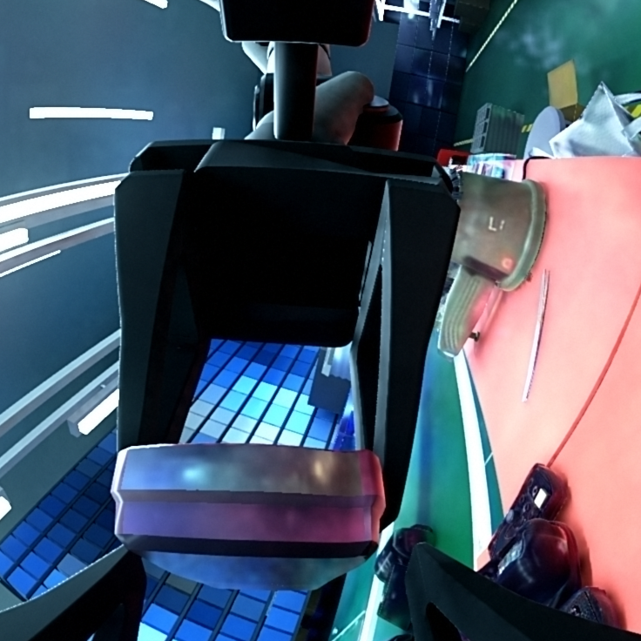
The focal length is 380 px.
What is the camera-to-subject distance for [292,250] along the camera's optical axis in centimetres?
13.6

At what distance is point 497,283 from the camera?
1.493 feet

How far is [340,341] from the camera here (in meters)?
0.138

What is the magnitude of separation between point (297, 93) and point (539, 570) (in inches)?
9.90

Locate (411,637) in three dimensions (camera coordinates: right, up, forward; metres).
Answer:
(0.127, -0.385, 0.344)

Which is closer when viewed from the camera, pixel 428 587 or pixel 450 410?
pixel 428 587

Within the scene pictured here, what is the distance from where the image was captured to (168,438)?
7.9cm

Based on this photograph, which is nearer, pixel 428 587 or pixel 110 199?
pixel 428 587

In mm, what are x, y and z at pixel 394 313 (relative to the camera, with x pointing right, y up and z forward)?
(15, 2, 76)

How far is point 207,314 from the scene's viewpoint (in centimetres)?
12.7

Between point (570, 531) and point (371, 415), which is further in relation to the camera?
point (570, 531)

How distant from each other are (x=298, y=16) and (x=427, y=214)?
0.064 m

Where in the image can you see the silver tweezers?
[541, 313]

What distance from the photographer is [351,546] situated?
4.7 cm

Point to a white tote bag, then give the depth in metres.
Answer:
[624,138], 0.516 metres

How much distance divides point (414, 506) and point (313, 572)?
0.668 m

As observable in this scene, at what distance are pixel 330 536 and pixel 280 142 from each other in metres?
0.103

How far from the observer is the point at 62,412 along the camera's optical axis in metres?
0.926

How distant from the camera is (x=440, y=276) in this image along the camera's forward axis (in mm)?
80
